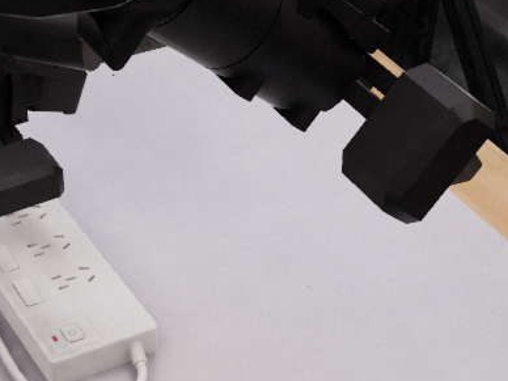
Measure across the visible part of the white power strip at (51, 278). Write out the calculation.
True span: about 9.0 cm
Edges: (2, 312), (96, 248)
Span in pixels = sqrt((96 - 2)^2 + (312 - 248)^2) = 114 px
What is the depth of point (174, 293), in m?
1.046
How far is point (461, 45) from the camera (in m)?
2.216
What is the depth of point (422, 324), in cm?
101.8
